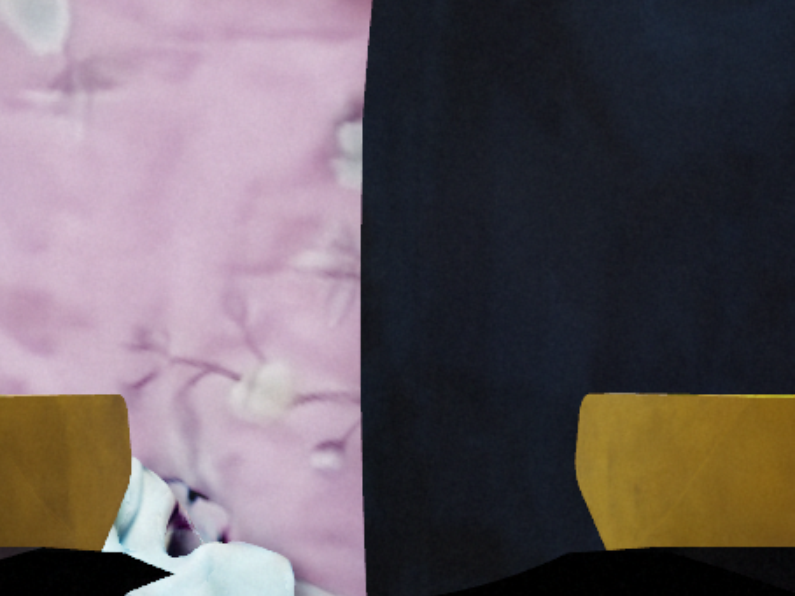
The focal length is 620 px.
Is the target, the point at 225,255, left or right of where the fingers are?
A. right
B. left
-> B
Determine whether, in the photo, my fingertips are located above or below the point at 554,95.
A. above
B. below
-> B
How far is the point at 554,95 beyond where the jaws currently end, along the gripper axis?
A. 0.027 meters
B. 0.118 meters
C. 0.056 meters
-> C
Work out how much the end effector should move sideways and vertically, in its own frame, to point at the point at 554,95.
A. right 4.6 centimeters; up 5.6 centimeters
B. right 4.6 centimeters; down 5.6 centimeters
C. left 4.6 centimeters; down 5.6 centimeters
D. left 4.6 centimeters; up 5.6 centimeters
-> A
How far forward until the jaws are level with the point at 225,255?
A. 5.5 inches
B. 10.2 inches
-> A
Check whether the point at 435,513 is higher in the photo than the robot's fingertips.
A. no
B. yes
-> A
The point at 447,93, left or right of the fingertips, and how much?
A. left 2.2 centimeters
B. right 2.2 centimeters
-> B
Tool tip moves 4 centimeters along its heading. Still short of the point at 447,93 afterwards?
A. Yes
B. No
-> A
